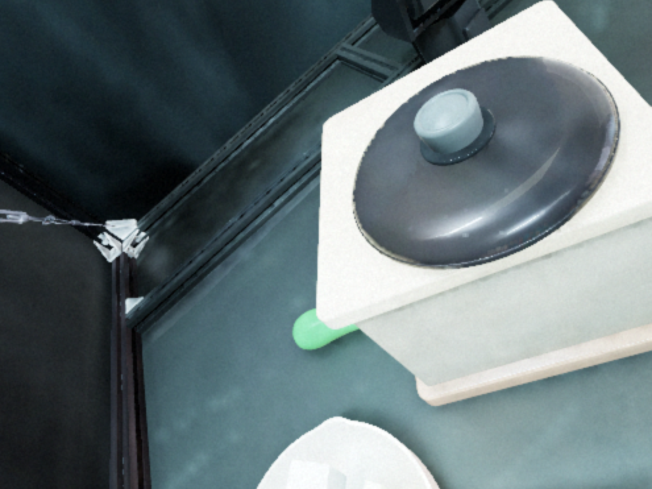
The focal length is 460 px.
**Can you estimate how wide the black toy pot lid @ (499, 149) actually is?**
11.0 cm

